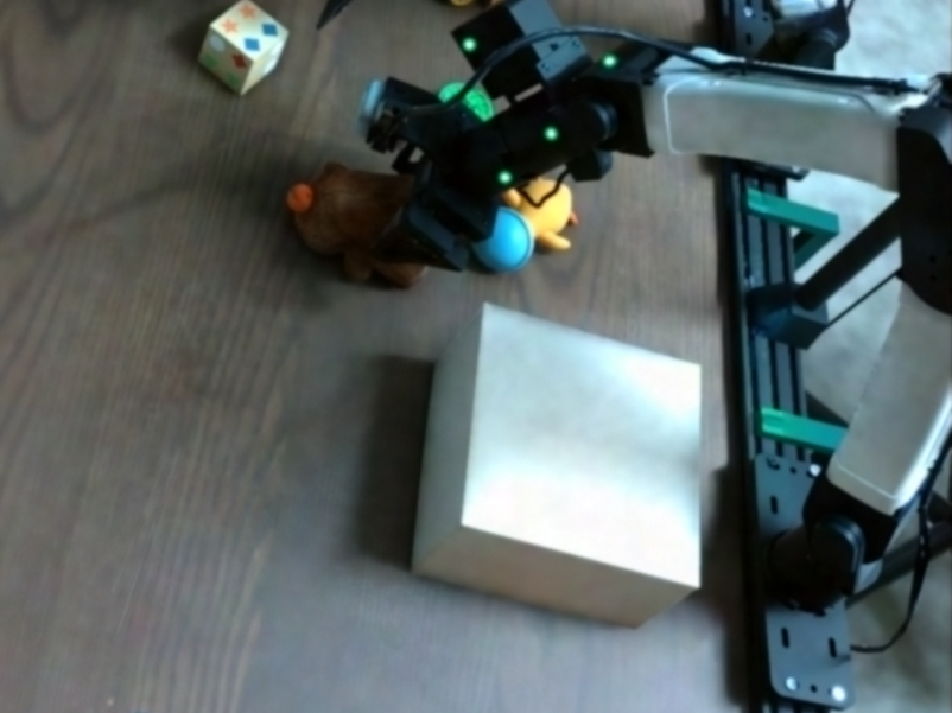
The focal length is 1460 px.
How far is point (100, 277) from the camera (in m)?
1.131
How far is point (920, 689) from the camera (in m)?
2.039
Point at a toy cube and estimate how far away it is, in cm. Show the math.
Pixel: (246, 53)
Edge pixels: (217, 76), (267, 15)
Size in pixels = sqrt((267 - 217)^2 + (76 - 15)^2) = 79 px
Physical size: about 6.8 cm
Depth = focal length * physical size / size in pixels = 1460 * 6.8 / 79 = 125.7 cm
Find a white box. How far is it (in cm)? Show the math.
Pixel: (545, 431)
Edge pixels: (426, 432), (698, 503)
Size in pixels = sqrt((698 - 426)^2 + (503 - 432)^2) = 281 px
Physical size: about 20.8 cm
Depth = focal length * physical size / size in pixels = 1460 * 20.8 / 281 = 108.1 cm
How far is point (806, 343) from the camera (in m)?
1.274
